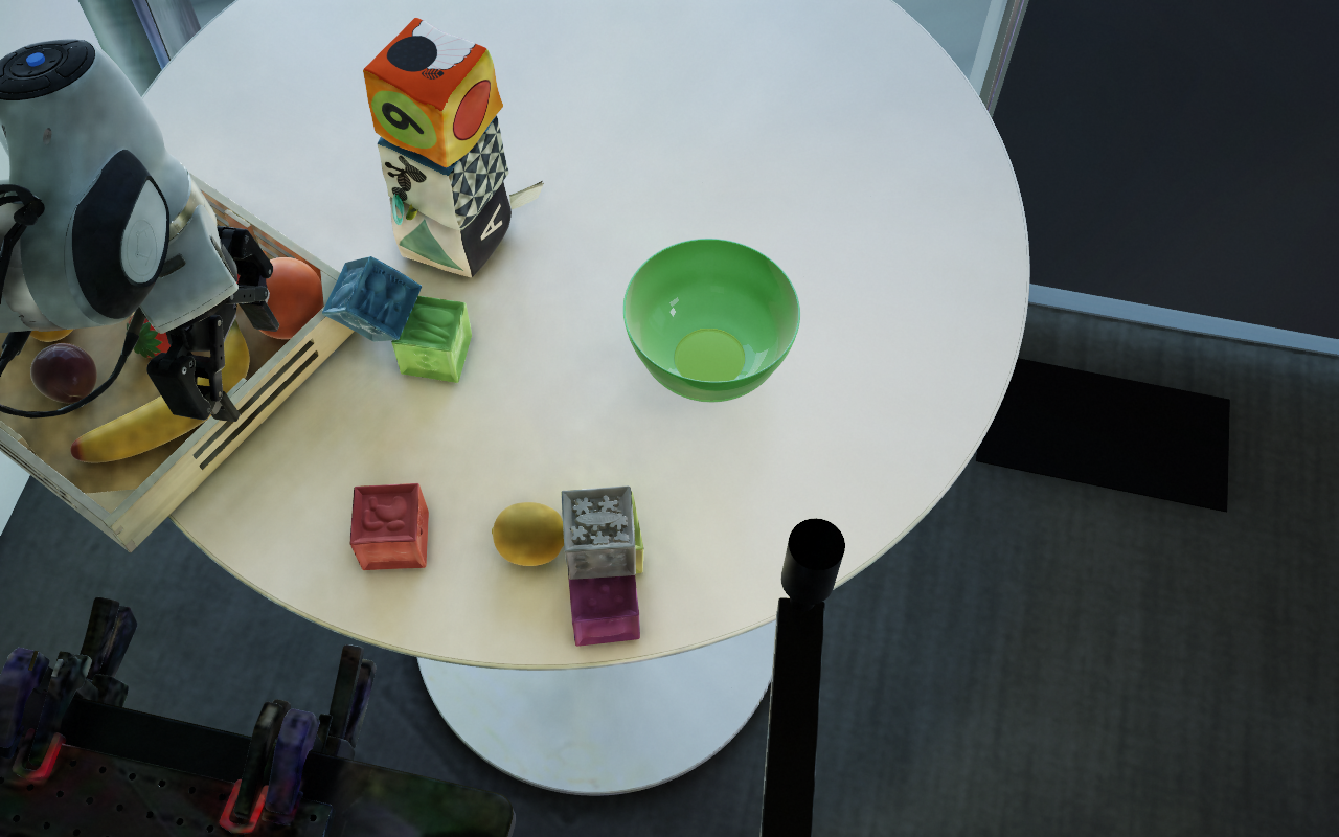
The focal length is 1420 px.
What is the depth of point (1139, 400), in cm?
251.7
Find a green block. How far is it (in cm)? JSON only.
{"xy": [422, 355], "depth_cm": 126.5}
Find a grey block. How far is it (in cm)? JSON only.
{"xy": [587, 521], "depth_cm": 110.6}
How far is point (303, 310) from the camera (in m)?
1.261
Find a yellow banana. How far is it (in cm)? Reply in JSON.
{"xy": [128, 430], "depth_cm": 121.9}
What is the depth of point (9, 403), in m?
1.269
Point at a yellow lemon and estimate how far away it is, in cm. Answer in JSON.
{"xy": [541, 539], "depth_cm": 116.7}
